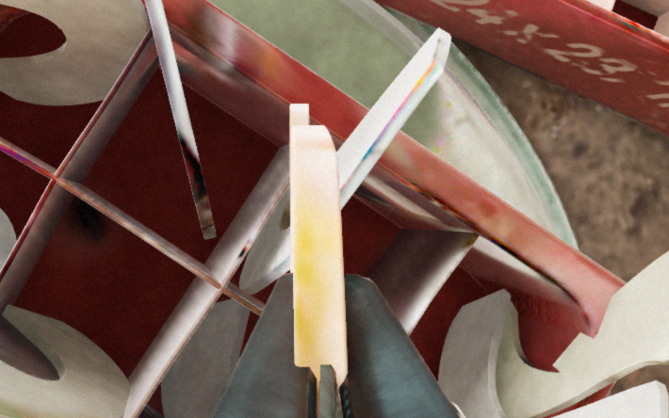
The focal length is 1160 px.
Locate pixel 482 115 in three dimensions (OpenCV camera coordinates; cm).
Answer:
(6.5, -4.1, 51.4)

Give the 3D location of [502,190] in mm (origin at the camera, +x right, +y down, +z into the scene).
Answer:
(69, -8, 481)

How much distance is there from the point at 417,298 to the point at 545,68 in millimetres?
290

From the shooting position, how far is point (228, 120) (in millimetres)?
448

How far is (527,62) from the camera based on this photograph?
630 mm

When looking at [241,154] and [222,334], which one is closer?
[222,334]

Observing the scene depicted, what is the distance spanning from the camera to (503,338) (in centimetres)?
42.7

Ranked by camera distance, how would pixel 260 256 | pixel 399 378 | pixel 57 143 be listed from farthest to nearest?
pixel 57 143 → pixel 260 256 → pixel 399 378

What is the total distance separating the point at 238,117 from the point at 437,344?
4.72 inches

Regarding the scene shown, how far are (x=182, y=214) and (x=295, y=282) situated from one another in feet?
1.192

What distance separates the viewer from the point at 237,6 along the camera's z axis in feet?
1.515

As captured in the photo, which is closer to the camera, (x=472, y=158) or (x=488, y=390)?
(x=488, y=390)

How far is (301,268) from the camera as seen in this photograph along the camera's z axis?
87mm

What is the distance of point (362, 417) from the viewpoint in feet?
0.248

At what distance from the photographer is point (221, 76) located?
0.373 meters

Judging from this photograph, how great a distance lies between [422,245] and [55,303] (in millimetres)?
143

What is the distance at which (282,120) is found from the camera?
15.12 inches

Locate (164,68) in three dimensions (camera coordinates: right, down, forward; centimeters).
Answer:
(-4.4, -3.6, 29.7)

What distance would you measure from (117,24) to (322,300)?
277 mm

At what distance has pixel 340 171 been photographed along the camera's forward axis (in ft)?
1.064

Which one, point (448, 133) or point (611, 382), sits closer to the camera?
point (611, 382)

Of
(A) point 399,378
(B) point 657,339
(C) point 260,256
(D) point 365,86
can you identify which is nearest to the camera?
(A) point 399,378

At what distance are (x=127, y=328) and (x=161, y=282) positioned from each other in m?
0.022
